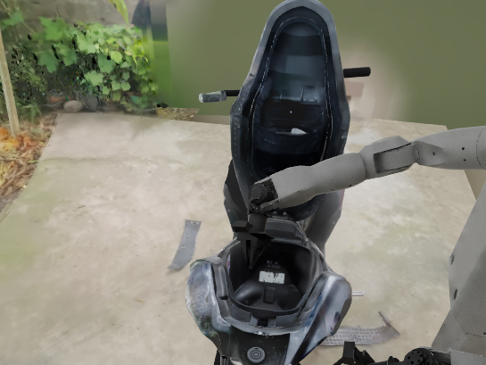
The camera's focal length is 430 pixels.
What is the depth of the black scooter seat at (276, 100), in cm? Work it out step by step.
Physical size ≈ 40.3 cm
Edge pixels: (230, 109), (345, 89)
Size in pixels = √((345 - 230)² + (109 - 89)²) = 117 px
Distance = focal length × physical size / size in pixels = 430 × 40.3 / 117 = 148.1 cm
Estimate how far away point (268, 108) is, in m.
1.49
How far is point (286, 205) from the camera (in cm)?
131.0
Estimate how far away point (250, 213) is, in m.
1.29
